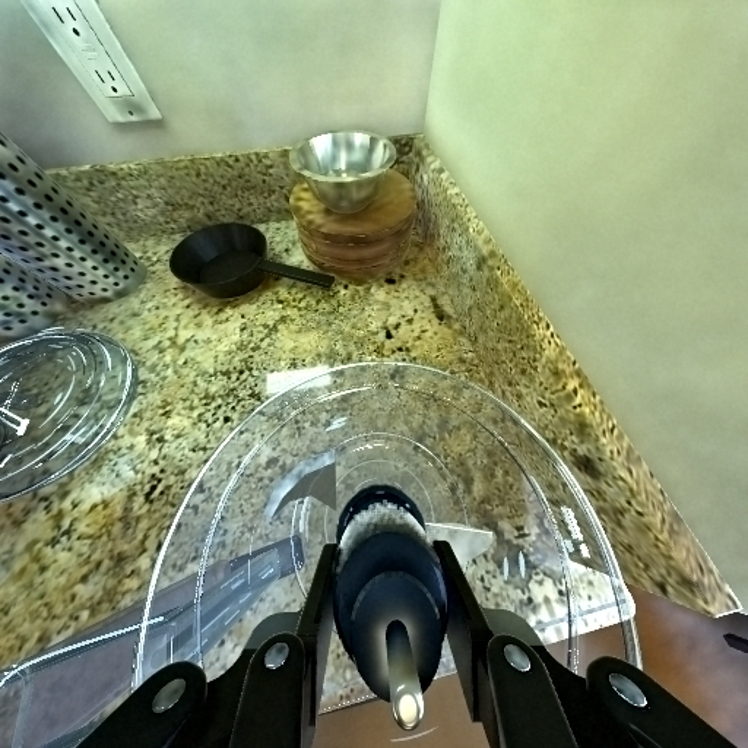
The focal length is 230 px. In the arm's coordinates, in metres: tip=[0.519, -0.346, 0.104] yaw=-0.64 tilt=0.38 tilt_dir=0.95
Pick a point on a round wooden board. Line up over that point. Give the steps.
Round wooden board: pixel (344, 257)
Spot straight below the gripper: (381, 530)
Gap right in the picture ≈ -0.050 m
Gap up in the picture ≈ 0.332 m
Picture right, in the arm's axes = (cos(yaw), sin(yaw)) = (cos(-0.64), sin(-0.64)) = (0.802, -0.597)
Picture up, in the arm's axes = (-sin(yaw), cos(yaw)) = (0.597, 0.802)
Move = gap right · picture right + gap up · picture up = -0.050 · (0.802, -0.597) + 0.332 · (0.597, 0.802) = (0.158, 0.296) m
Target = tip + move = (0.519, -0.346) + (0.158, 0.296) = (0.677, -0.050) m
Length of the move = √(0.158² + 0.296²) = 0.336 m
Already lined up (within 0.02 m)? 0.336 ≥ 0.02, so no
